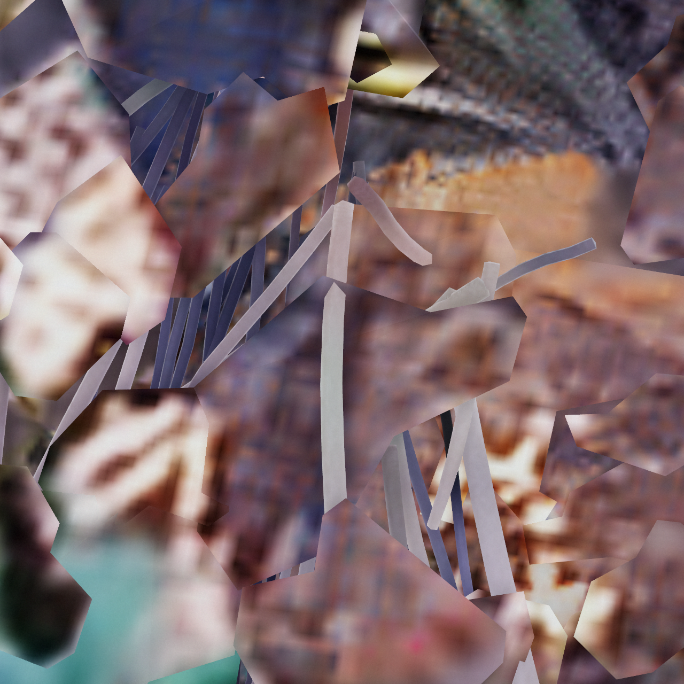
From the viewpoint of this photo, the point at (154, 191) is 5 in away.
From where the picture was taken, the point at (535, 671) is about 4 in away.
The depth of the point at (191, 94) is 5 in.
Comparing the point at (329, 403) with the point at (130, 361), the object at greater depth is the point at (130, 361).
The range from the camera to the point at (466, 584) is 5 in.
The depth of the point at (156, 89) is 4 in.
